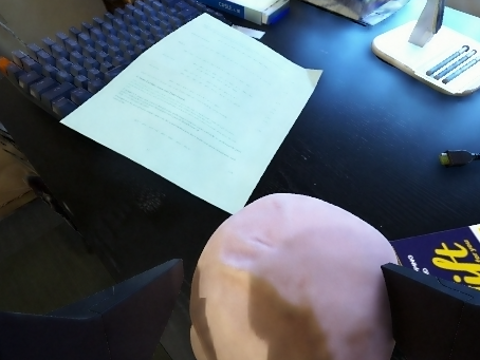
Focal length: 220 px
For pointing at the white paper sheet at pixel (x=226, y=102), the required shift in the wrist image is up.
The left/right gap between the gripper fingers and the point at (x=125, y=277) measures 4.9 inches to the left.
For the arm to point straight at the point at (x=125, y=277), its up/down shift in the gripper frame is 2.1 inches down.
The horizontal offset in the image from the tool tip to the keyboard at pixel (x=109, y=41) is 8.2 inches to the left.
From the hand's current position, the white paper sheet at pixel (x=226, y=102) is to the left.
